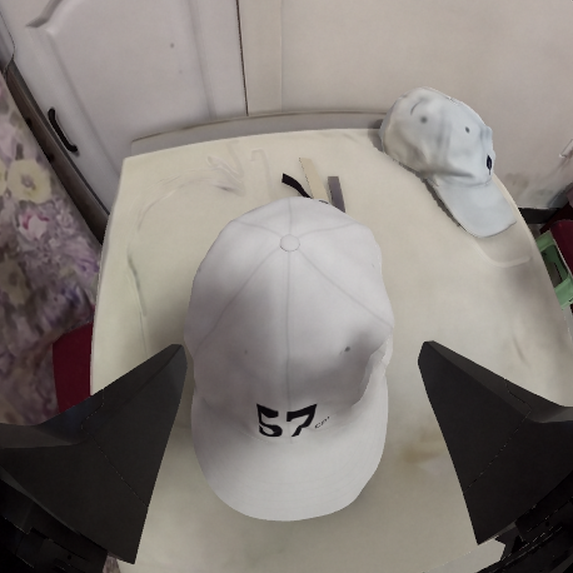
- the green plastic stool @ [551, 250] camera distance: 34.4 inches
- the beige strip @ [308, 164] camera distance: 15.3 inches
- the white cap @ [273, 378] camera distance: 5.9 inches
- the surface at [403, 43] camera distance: 13.5 inches
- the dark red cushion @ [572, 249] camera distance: 24.5 inches
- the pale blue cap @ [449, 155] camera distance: 12.3 inches
